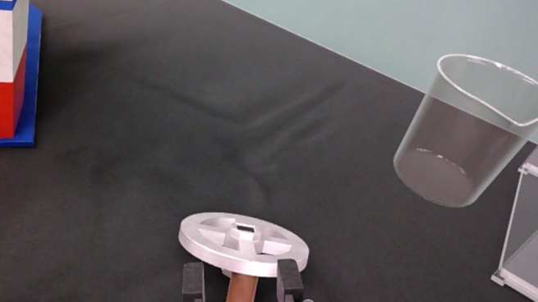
in-plane offset from the gripper's centerline to the surface at (63, 106): left: 13.0 cm / up: 2.3 cm
the handwheel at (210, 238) side relative to gripper (left/right): left
distance from fingertips to the surface at (331, 213): 13.5 cm
